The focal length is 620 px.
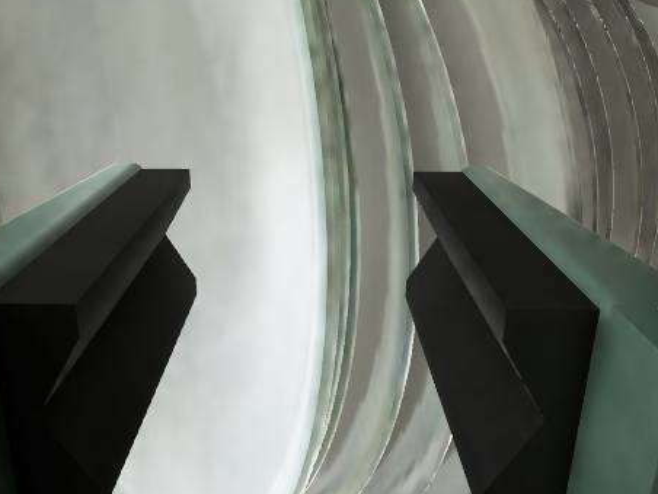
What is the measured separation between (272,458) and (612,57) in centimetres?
16.7

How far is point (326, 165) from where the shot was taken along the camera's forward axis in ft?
0.325

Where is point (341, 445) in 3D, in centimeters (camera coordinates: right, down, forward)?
(0.4, 5.8, 18.1)

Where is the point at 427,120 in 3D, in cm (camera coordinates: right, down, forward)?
(2.3, -3.0, 14.8)

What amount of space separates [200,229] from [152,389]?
0.342 ft

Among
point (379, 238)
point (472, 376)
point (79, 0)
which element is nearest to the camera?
point (472, 376)

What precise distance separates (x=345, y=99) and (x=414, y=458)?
0.339ft

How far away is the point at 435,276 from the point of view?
0.303 feet

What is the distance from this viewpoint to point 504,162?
161 mm

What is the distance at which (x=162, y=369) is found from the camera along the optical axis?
3.11 inches

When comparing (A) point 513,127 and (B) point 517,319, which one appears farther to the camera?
(A) point 513,127

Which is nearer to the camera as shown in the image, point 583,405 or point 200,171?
point 583,405

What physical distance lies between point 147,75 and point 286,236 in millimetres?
88

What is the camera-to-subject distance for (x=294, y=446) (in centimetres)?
12.5

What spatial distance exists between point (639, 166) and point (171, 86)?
0.498 ft

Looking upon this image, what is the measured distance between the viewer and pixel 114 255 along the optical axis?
60mm

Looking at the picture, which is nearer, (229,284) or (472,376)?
(472,376)

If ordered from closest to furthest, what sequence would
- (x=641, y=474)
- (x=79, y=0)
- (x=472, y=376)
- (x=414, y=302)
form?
(x=641, y=474) → (x=472, y=376) → (x=414, y=302) → (x=79, y=0)

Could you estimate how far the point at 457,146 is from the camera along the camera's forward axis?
140 mm

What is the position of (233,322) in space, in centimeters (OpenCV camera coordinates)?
(-2.6, 2.0, 16.7)

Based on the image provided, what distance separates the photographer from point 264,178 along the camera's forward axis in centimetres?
13.5

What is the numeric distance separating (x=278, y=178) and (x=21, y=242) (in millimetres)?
69

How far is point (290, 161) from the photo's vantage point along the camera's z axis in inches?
4.53
